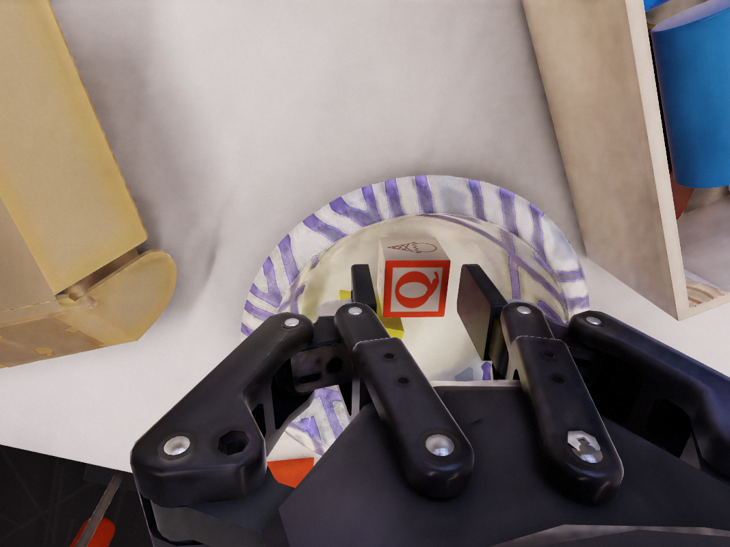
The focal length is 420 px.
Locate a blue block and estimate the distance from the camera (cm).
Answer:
(722, 87), 14.1 cm

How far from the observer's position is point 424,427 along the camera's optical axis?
77 mm

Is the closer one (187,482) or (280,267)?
(187,482)

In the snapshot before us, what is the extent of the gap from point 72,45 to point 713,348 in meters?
0.34

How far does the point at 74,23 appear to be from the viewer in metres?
0.16

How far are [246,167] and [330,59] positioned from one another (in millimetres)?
56

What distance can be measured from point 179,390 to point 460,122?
0.648 ft

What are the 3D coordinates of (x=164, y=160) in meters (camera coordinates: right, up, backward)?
(-0.086, 0.048, -0.180)

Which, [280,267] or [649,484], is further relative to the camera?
[280,267]

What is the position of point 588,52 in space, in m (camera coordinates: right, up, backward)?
(0.071, 0.071, -0.137)

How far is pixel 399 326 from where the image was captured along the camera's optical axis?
188mm

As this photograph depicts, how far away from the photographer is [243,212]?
7.53 inches

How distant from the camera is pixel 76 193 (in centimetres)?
14.0

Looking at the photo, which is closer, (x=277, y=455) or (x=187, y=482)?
(x=187, y=482)

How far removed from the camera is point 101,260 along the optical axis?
149 millimetres

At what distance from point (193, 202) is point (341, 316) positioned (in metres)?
0.11

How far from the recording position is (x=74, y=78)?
128mm

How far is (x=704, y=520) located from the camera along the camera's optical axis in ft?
0.23

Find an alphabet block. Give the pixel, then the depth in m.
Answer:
(421, 260), 0.172 m
